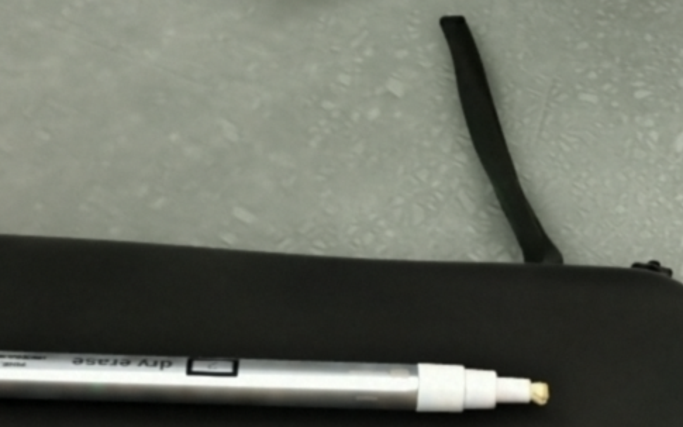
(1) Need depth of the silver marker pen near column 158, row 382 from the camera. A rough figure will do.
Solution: 34 centimetres
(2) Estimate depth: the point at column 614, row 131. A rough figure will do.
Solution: 49 centimetres
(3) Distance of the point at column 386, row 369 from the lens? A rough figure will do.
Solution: 34 centimetres
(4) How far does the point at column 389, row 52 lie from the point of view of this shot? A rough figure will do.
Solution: 51 centimetres
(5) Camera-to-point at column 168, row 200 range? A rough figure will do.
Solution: 46 centimetres
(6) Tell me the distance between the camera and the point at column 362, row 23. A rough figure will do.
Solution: 52 centimetres
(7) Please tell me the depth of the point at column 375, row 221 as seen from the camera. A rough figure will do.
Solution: 46 centimetres
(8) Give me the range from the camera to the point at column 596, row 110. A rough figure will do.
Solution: 49 centimetres
